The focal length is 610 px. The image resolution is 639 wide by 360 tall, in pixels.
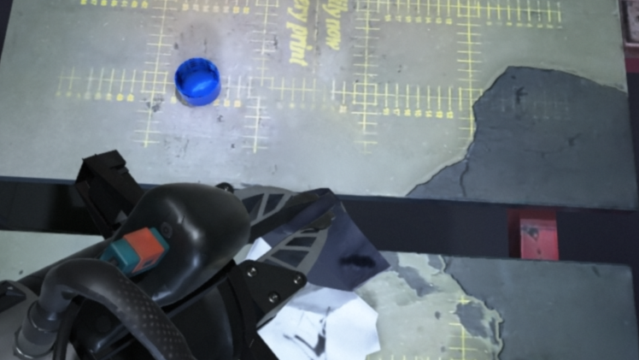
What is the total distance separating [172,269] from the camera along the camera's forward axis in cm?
18.9

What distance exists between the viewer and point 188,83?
0.576m

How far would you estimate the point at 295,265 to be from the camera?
30.8cm

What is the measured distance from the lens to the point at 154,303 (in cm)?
15.3

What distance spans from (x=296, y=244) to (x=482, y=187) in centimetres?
29.3

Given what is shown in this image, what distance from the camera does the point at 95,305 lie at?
19.3cm

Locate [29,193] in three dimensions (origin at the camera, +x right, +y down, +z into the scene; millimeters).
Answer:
(-613, 29, 1287)

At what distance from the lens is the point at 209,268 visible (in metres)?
0.194

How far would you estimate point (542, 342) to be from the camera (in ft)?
1.692

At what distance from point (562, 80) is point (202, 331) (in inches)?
18.84

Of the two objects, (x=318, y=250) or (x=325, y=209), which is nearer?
(x=318, y=250)

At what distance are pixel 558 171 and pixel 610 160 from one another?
0.051 m

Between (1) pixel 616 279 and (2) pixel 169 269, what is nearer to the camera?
(2) pixel 169 269

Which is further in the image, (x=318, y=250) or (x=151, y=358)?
(x=318, y=250)

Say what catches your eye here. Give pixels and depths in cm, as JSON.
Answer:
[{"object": "blue plastic cap", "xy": [200, 90], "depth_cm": 57.4}]

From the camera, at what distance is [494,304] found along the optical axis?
1.719 feet

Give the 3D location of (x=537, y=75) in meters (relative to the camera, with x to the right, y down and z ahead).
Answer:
(0.210, -0.100, 0.588)

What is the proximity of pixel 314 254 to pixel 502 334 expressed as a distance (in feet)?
0.933
